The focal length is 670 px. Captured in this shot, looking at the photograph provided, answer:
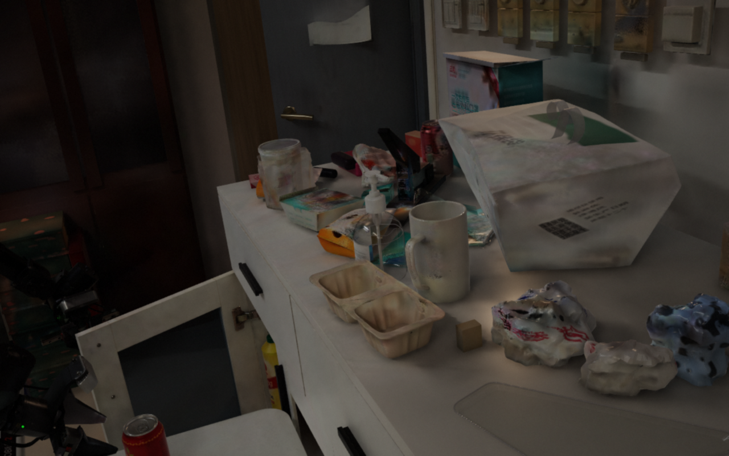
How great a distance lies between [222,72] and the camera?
2.684 m

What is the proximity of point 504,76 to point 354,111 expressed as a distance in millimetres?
981

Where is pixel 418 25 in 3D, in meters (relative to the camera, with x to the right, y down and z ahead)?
(0.155, -0.582, 1.933)

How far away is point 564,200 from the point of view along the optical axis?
90.0cm

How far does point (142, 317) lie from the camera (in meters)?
1.475

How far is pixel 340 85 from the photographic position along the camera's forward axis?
7.086ft

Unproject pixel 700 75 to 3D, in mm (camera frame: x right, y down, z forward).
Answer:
(565, -256, 1129)

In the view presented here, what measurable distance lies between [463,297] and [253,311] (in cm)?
84.6

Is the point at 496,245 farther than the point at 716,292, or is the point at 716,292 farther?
the point at 496,245

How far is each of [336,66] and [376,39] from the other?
16.2 centimetres

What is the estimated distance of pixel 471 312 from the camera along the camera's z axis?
0.890m

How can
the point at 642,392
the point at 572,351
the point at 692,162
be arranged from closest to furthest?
the point at 642,392
the point at 572,351
the point at 692,162

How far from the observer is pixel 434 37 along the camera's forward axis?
1.905 meters

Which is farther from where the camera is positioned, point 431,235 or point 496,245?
point 496,245

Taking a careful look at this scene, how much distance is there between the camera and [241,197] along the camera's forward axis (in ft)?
4.807

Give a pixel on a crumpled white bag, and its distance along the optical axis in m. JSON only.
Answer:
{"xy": [528, 338], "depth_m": 0.732}

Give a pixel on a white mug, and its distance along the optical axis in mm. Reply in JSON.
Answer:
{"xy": [428, 260], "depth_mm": 900}

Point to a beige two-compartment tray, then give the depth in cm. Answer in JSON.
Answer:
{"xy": [371, 301], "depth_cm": 85.3}

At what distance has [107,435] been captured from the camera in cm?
147.9

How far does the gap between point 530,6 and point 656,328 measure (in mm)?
930
